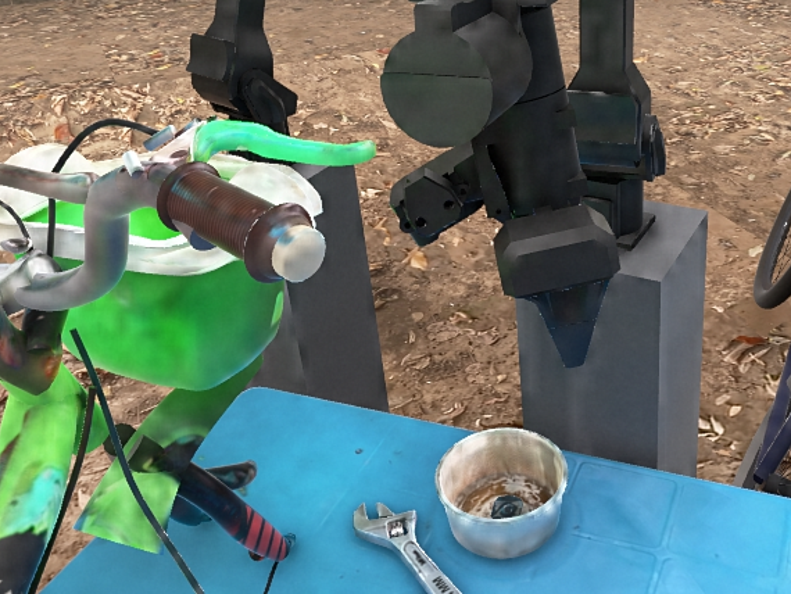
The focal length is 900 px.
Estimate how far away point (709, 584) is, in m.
0.700
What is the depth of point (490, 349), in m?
2.156
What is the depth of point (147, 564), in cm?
74.4
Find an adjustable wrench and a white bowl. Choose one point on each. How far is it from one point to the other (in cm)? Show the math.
Adjustable wrench: pixel (405, 543), depth ≈ 73.6 cm
White bowl: pixel (457, 476), depth ≈ 78.4 cm
Gap in the image plane ≈ 5.5 cm
Depth gap = 78.4 − 73.6 = 4.8 cm
Total distance = √(gap in the image plane² + depth gap²) = √(5.5² + 4.8²) = 7.3 cm
